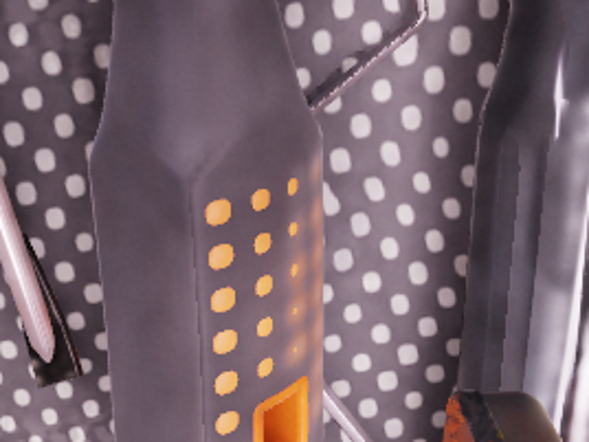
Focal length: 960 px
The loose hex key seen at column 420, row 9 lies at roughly 136 mm from the camera.
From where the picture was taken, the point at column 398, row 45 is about 137 mm away.
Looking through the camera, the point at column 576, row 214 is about 126 mm away.
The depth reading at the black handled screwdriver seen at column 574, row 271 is 129 mm.
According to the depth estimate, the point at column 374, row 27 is 139 mm from the camera.
